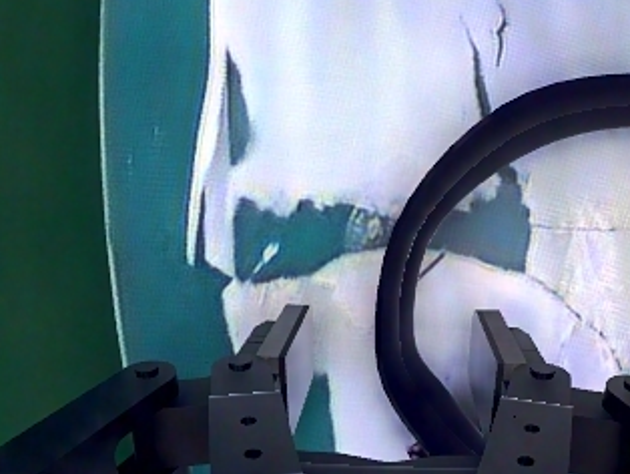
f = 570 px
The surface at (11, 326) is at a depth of 18 centimeters.
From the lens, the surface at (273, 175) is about 16 centimeters away.
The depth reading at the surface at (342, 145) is 16 centimeters.
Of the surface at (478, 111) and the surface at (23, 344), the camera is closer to the surface at (478, 111).
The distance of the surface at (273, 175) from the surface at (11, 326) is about 11 centimeters.
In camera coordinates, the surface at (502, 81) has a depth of 15 centimeters.
